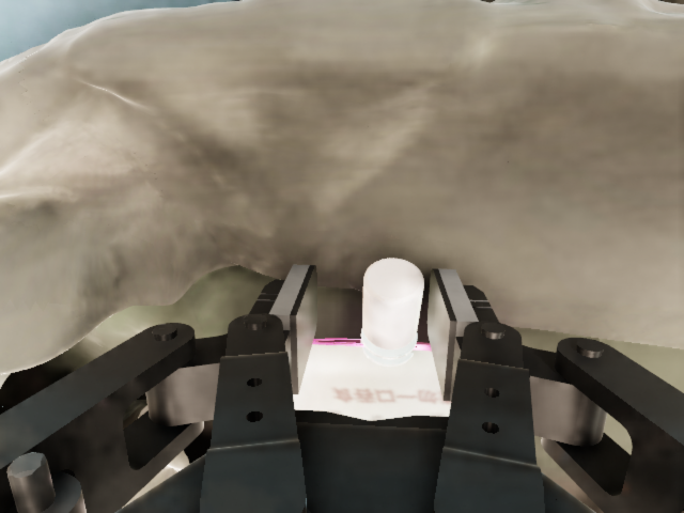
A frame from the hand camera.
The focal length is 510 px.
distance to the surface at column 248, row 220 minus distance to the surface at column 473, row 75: 2.4 inches.
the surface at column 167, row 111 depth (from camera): 4.1 inches.
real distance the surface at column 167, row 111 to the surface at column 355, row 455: 3.0 inches.
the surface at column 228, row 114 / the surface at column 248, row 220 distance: 1.8 inches.
